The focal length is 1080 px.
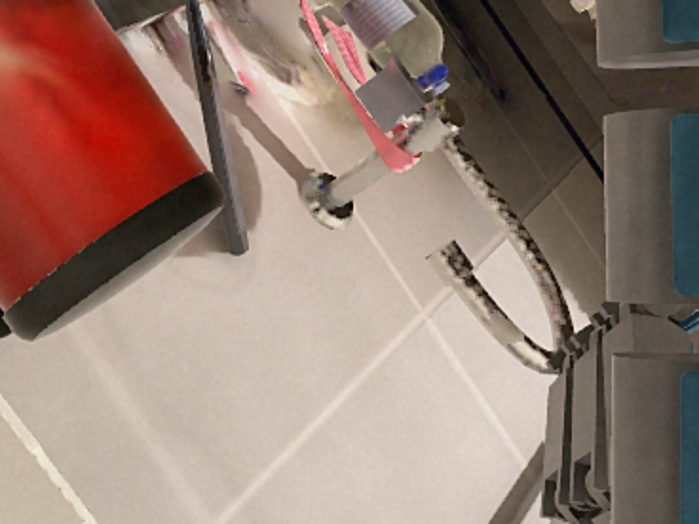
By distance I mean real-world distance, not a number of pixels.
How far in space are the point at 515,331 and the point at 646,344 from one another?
31.3 centimetres

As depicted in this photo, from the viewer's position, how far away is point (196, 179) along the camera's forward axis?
50.1 cm

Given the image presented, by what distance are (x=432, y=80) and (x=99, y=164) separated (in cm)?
47.0

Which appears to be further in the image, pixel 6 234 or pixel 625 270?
pixel 6 234

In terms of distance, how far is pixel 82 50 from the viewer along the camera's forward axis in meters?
0.48

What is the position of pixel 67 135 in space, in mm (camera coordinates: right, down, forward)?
(-125, -56, 467)

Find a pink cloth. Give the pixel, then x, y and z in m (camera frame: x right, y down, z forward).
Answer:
(397, 166), at (0.037, -0.076, 0.852)

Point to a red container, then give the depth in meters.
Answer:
[33,65], 0.467 meters

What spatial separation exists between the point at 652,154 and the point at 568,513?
0.33 meters

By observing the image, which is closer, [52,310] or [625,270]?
[625,270]

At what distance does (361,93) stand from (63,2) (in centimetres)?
36.3

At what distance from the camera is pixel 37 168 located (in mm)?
464

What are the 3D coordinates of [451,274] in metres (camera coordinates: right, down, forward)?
(0.063, 0.007, 0.687)

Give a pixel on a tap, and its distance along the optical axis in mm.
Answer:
(333, 215), 900 mm

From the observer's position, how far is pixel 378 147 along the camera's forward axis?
0.85m

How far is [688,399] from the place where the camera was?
0.13 meters

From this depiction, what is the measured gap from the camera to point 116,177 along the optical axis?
0.47 meters

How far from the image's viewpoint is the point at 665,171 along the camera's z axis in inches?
5.37

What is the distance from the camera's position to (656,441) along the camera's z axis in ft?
0.45
